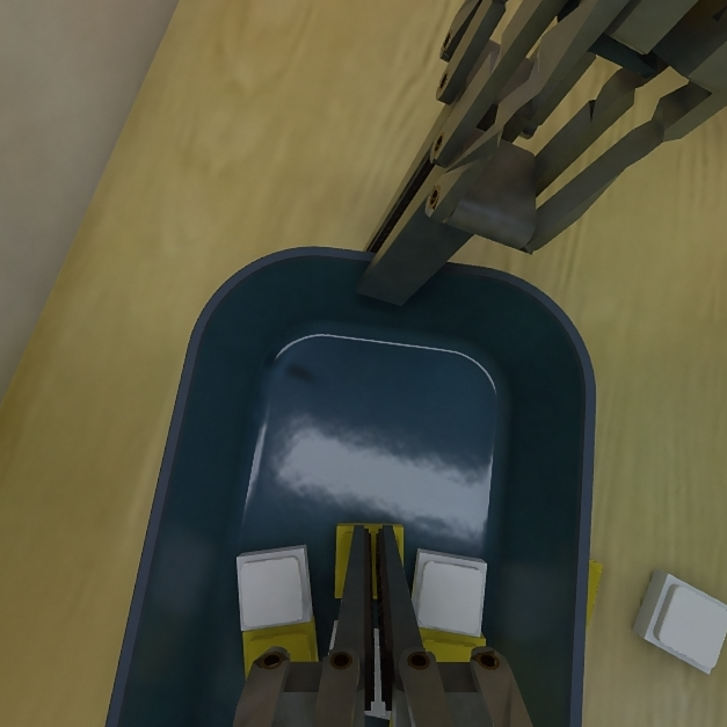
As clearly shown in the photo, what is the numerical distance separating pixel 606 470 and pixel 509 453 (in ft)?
0.175

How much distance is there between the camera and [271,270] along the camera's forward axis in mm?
191

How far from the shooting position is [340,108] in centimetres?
27.0

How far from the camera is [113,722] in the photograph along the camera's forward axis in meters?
0.152

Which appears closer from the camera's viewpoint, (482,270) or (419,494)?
(482,270)

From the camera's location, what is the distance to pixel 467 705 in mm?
115

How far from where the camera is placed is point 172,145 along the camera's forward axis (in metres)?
0.264

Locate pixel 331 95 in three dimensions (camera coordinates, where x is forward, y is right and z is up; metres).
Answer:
(0.272, -0.019, 0.162)

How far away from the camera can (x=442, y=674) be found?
0.394 feet

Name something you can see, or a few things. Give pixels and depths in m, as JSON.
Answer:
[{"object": "white brick", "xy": [676, 622], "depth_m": 0.200}]

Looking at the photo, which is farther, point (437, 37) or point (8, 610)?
point (437, 37)

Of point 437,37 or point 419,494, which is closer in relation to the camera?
point 419,494

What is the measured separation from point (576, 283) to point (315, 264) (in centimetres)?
14.9

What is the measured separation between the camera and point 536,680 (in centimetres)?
17.3

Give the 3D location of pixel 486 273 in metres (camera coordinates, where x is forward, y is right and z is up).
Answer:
(0.186, 0.051, 0.037)

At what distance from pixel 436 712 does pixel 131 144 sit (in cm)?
30.4

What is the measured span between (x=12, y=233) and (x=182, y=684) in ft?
0.707

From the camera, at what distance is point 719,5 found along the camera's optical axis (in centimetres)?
6.9
